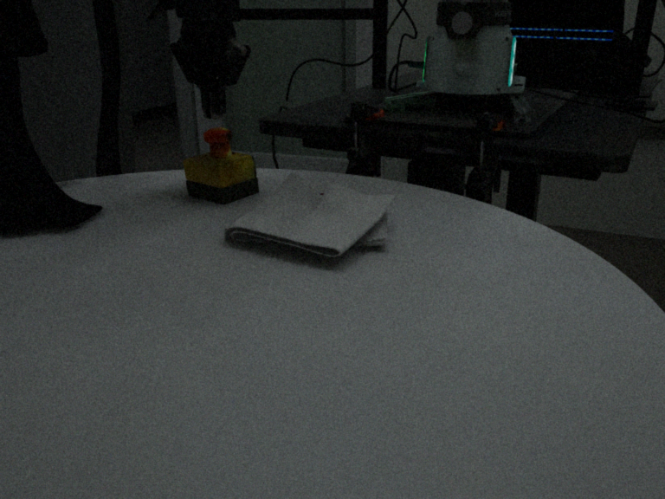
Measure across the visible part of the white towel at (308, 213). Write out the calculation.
Actual size: about 15.8 cm
Endpoints: (255, 207), (386, 224)
Size in the image = sqrt((386 - 255)^2 + (224 - 207)^2) = 132 px
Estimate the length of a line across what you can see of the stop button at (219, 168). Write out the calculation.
Actual size: about 10.6 cm
Endpoints: (213, 128), (225, 204)
Size in the image = sqrt((225 - 213)^2 + (204 - 128)^2) = 77 px
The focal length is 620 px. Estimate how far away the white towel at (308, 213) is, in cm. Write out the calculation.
Depth = focal length * actual size / size in the image = 620 * 15.8 / 132 = 74.2 cm
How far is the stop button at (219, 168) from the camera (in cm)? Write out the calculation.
Depth = focal length * actual size / size in the image = 620 * 10.6 / 77 = 85.4 cm
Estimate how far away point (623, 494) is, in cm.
34.5
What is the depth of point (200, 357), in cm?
47.9
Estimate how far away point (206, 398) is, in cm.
43.0
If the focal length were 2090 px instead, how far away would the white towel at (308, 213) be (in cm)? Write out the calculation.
Depth = focal length * actual size / size in the image = 2090 * 15.8 / 132 = 250.2 cm
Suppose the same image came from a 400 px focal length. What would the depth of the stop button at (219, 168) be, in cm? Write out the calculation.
Depth = focal length * actual size / size in the image = 400 * 10.6 / 77 = 55.1 cm
